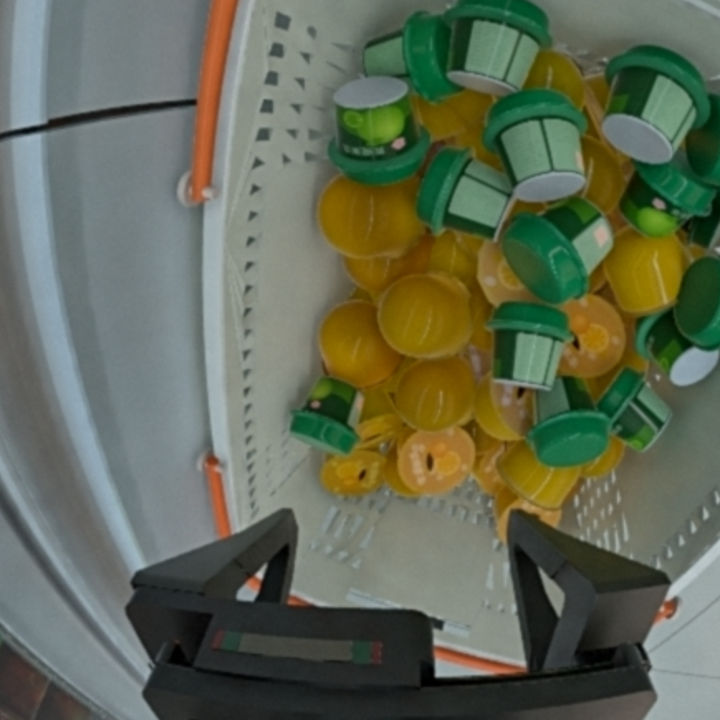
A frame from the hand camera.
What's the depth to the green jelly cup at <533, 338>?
It's 0.262 metres away.
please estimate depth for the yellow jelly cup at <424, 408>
Somewhere near 0.330 metres.
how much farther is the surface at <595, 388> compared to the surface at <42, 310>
0.179 metres, approximately.
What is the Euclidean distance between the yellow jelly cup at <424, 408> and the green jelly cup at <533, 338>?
The distance is about 0.101 metres.
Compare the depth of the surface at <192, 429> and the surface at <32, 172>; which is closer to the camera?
The surface at <32, 172> is the nearer one.
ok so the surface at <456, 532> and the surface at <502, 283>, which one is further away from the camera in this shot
The surface at <456, 532> is farther.
